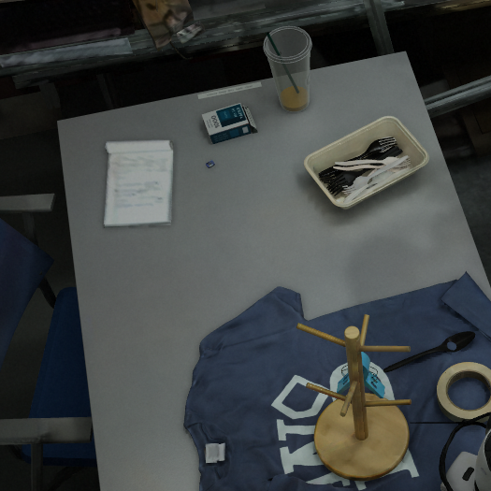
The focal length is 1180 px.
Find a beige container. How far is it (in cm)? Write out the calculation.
Pixel: (318, 163)
Endpoints: (320, 186), (413, 136)
Span in the image = sqrt((413 - 320)**2 + (186 - 136)**2) = 106 px
True span ~ 21.6 cm
Distance = focal length * true span / span in the image = 1180 * 21.6 / 106 = 240.5 cm
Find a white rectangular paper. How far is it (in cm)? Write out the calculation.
Pixel: (139, 194)
Endpoints: (106, 183), (172, 183)
Span in the image = 172 - 106 = 66 px
True span ~ 13.5 cm
Distance = focal length * true span / span in the image = 1180 * 13.5 / 66 = 241.4 cm
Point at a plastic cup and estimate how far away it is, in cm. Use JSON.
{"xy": [297, 81], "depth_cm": 240.0}
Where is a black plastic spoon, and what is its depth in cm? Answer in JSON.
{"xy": [456, 339], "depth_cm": 214.0}
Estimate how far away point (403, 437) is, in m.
2.023
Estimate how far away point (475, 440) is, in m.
2.027
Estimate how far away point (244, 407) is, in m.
2.087
